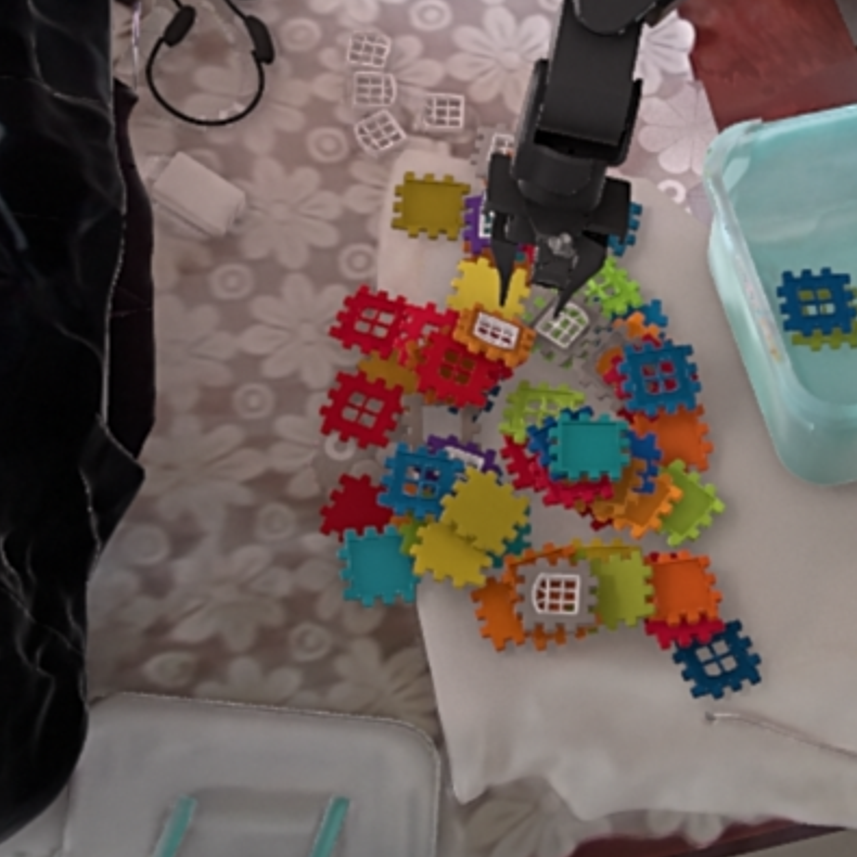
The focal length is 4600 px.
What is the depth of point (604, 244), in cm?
318.5
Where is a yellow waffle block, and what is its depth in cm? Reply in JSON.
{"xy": [421, 205], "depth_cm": 337.2}
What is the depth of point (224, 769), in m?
3.11
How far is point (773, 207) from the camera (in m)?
3.36
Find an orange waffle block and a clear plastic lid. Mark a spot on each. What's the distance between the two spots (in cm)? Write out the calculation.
Orange waffle block: pixel (476, 315), depth ~ 329.0 cm
Clear plastic lid: pixel (241, 782), depth ~ 310.1 cm
Difference in the image plane ~ 35.0 cm
Depth difference = 329.0 - 310.1 = 18.9 cm
Distance = sqrt(difference in the image plane**2 + depth difference**2) = sqrt(35.0**2 + 18.9**2) = 39.8 cm
